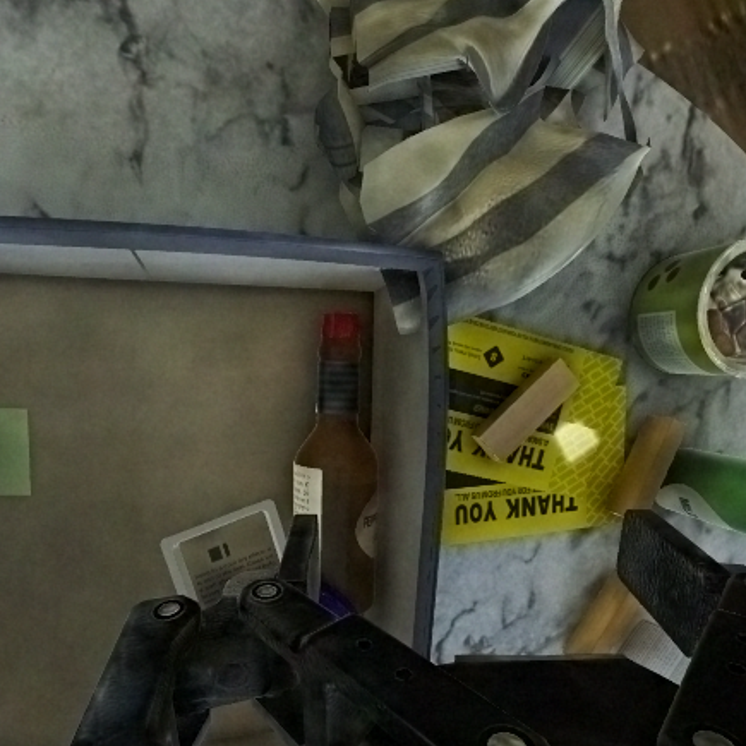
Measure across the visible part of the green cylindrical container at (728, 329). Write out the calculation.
Actual size ≈ 8.2 cm
Edge pixels: (708, 248), (740, 377)
Size in the image = sqrt((740 - 708)^2 + (377 - 248)^2) = 133 px
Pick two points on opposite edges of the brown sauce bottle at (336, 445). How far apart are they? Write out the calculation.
Actual size ≈ 14.4 cm
Edge pixels: (336, 336), (336, 588)
Size in the image = 588 - 336 = 252 px
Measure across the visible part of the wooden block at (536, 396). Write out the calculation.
Actual size ≈ 7.8 cm
Edge pixels: (483, 450), (567, 367)
Size in the image = sqrt((567 - 483)^2 + (450 - 367)^2) = 118 px
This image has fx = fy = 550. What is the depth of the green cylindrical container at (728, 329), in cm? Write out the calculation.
Distance = focal length * actual size / size in the image = 550 * 8.2 / 133 = 33.9 cm
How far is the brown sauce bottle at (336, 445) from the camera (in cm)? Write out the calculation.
Distance = focal length * actual size / size in the image = 550 * 14.4 / 252 = 31.4 cm
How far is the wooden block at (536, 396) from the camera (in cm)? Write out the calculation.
Distance = focal length * actual size / size in the image = 550 * 7.8 / 118 = 36.4 cm
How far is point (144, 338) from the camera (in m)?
0.324
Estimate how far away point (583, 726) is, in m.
0.080
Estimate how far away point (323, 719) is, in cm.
9.3
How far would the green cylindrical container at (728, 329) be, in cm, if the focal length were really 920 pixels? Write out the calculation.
Distance = focal length * actual size / size in the image = 920 * 8.2 / 133 = 56.7 cm
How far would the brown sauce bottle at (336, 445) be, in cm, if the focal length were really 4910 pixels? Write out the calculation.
Distance = focal length * actual size / size in the image = 4910 * 14.4 / 252 = 280.6 cm
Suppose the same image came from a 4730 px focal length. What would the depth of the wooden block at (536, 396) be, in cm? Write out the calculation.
Distance = focal length * actual size / size in the image = 4730 * 7.8 / 118 = 312.7 cm
